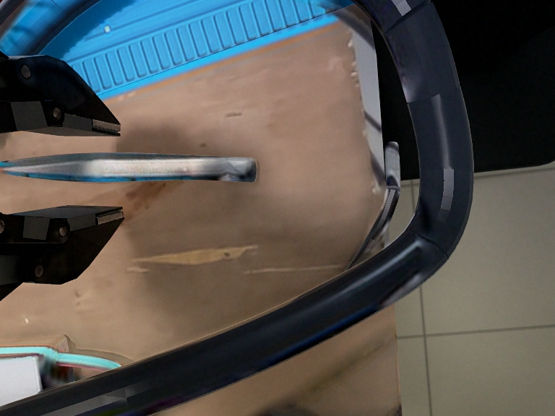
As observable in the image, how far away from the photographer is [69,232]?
0.407 ft

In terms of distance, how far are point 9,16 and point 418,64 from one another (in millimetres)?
183

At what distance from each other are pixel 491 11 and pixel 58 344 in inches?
22.07

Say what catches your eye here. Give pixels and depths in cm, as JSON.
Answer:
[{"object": "black hose", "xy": [223, 363], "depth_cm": 14.8}, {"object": "long steel tweezers", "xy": [157, 170], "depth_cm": 18.2}]

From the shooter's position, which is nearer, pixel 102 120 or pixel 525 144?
pixel 102 120

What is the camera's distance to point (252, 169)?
17.9 centimetres

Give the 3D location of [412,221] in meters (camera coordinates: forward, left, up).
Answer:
(0.168, -0.064, -0.006)

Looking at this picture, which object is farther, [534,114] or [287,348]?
[534,114]

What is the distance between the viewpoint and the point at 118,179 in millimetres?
185

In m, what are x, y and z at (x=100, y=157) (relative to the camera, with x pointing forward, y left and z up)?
(0.184, 0.091, 0.026)

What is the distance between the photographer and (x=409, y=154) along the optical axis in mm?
679

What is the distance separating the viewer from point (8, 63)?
101 mm

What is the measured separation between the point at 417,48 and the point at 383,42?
22.74 inches

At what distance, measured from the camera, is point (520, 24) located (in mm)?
505

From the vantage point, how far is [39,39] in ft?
0.56

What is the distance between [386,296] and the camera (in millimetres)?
157

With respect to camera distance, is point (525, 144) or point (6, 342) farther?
point (525, 144)

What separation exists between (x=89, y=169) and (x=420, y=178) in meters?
0.17
